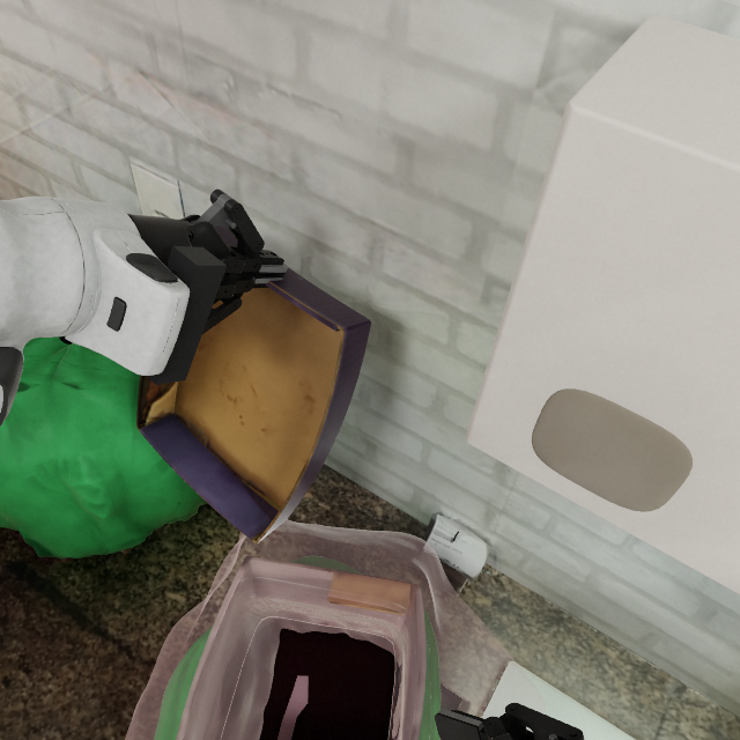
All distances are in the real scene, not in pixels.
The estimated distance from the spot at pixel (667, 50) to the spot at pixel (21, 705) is 92.2cm.
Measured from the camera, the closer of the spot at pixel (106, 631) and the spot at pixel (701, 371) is the spot at pixel (701, 371).
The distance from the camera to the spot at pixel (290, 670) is 79.3cm.
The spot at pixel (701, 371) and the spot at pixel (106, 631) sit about 78.4cm from each other.
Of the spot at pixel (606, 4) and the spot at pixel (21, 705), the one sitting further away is the spot at pixel (21, 705).
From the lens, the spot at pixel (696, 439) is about 42.4cm away.
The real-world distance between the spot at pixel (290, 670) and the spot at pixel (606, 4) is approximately 72.3cm.
